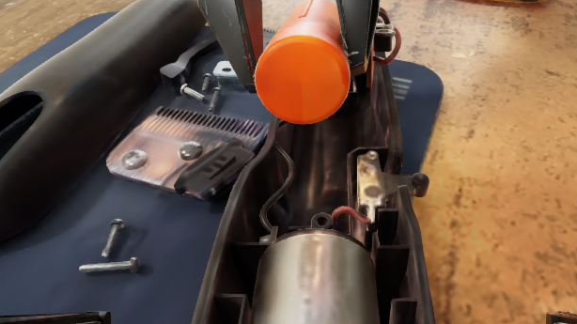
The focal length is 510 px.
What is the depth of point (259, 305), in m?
0.105
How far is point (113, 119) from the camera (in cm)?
18.3
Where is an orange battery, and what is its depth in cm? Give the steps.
Location: (285, 84)
Edge pixels: (254, 73), (345, 53)
Size in the image = √((345 − 254)² + (73 − 53)²) = 93 px
Physical size ≈ 1.8 cm
Depth = focal length × physical size ÷ size in the image = 510 × 1.8 ÷ 93 = 9.9 cm
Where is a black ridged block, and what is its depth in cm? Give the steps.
Location: (204, 174)
Edge pixels: (185, 192), (244, 148)
Size in the image = √((244 − 185)² + (192 − 148)²) = 74 px
Physical size ≈ 2.4 cm
Depth = focal length × physical size ÷ size in the image = 510 × 2.4 ÷ 74 = 16.5 cm
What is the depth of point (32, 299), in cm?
13.5
